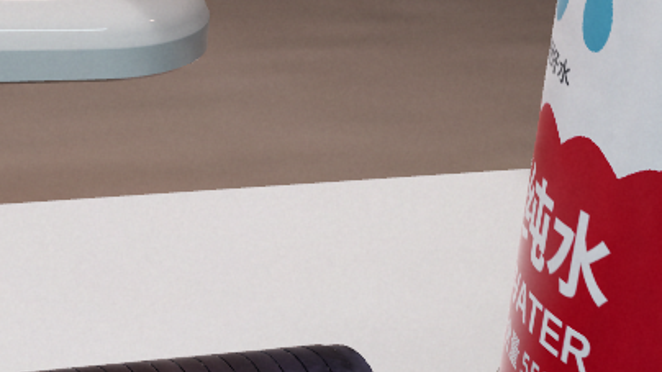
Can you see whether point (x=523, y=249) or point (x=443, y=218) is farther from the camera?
point (x=443, y=218)
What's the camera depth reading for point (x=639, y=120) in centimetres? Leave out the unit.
17.5
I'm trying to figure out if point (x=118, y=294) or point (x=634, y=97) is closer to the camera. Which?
point (x=634, y=97)
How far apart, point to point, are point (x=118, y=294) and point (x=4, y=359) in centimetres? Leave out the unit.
3.5
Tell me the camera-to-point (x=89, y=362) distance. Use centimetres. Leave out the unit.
28.4
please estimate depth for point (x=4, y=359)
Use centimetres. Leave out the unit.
28.2
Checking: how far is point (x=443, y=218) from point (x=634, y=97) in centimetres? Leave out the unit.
19.0
